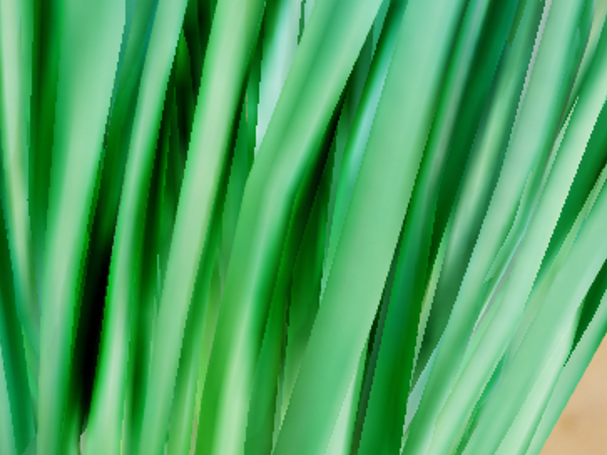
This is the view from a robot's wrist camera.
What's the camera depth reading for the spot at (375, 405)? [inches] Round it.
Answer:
Approximately 4 inches
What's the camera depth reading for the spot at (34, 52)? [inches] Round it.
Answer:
Approximately 3 inches
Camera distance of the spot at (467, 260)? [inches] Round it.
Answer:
Approximately 4 inches
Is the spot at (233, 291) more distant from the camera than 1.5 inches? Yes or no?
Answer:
Yes
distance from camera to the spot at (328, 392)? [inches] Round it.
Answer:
Approximately 3 inches
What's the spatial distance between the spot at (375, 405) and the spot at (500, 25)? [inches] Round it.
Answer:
Approximately 2 inches
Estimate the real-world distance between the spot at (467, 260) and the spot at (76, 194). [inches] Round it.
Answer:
Approximately 2 inches
